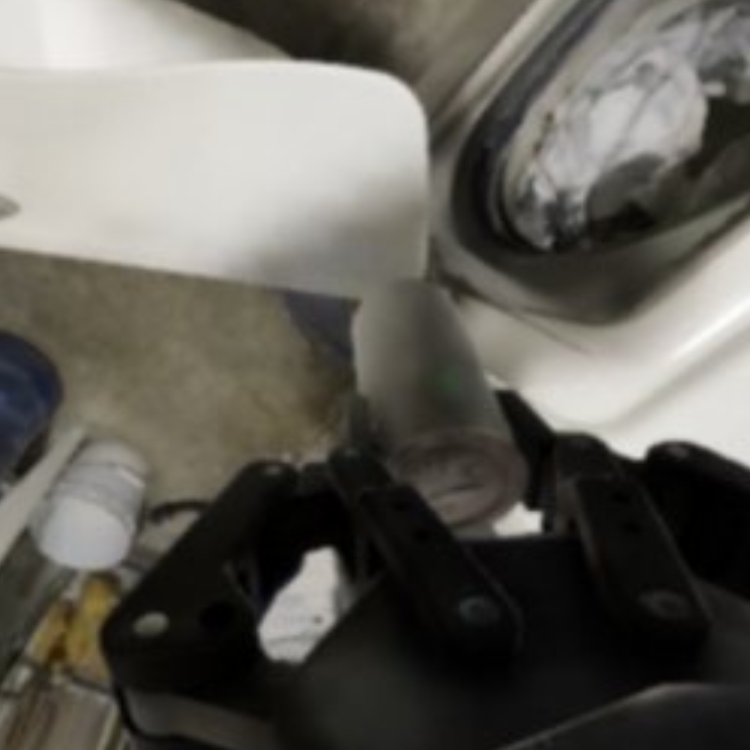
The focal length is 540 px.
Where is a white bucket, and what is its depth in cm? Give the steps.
Location: (116, 476)
Endpoints: (60, 563), (135, 450)
Span in pixels = sqrt((135 - 60)**2 + (563 - 450)**2) = 136 px
True span ~ 33.5 cm
Depth = focal length * true span / span in pixels = 540 * 33.5 / 136 = 133.0 cm
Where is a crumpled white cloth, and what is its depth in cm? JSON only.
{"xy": [718, 55], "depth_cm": 60.0}
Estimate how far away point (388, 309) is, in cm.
18.3
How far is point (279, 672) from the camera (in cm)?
8.2
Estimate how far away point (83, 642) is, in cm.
136.6
